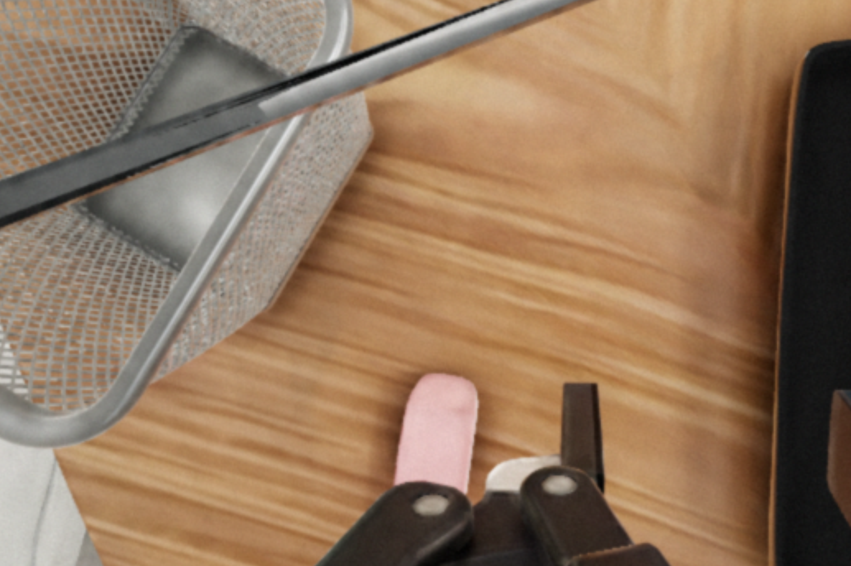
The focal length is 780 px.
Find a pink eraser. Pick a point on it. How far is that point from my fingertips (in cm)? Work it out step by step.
Where the fingertips would meet: pixel (708, 425), depth ≈ 16.2 cm
Pink eraser: pixel (422, 445), depth ≈ 22.4 cm
Ahead = object depth - fingertip depth = 22.4 - 16.2 = 6.2 cm
Right of the fingertips ≈ -6.8 cm
Down from the fingertips ≈ 2.4 cm
Distance = √(ahead² + right² + down²) = √(6.2² + (-6.8)² + 2.4²) = 9.5 cm
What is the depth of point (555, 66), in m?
0.25
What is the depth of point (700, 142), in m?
0.24
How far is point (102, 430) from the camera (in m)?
0.13
